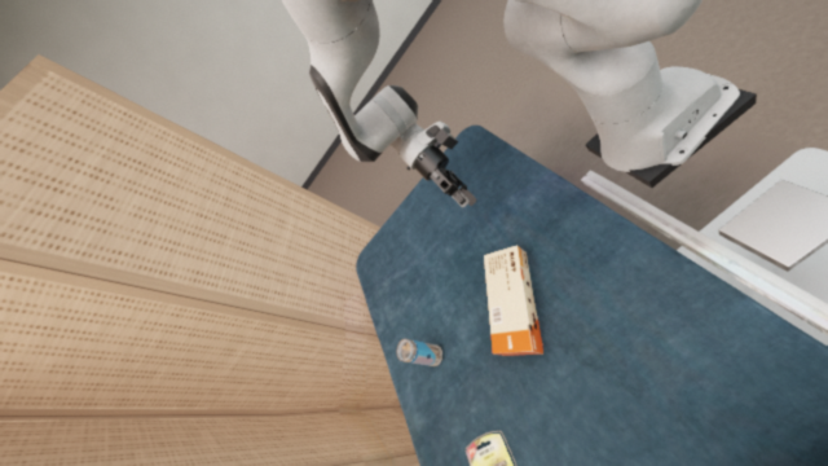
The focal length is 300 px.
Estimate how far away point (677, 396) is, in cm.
46.5
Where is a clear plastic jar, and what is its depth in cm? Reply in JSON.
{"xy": [431, 354], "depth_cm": 75.1}
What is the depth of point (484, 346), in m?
0.71
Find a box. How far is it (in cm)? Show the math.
Position in the image: (510, 303)
Edges: (508, 247), (518, 354)
Apparent size = sqrt((518 - 508)^2 + (354 - 247)^2) = 107 px
Actual size ≈ 22.9 cm
Distance = focal length * actual size / apparent size = 300 * 22.9 / 107 = 64.2 cm
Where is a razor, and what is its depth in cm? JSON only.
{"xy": [493, 451], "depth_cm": 61.1}
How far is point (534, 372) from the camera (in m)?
0.62
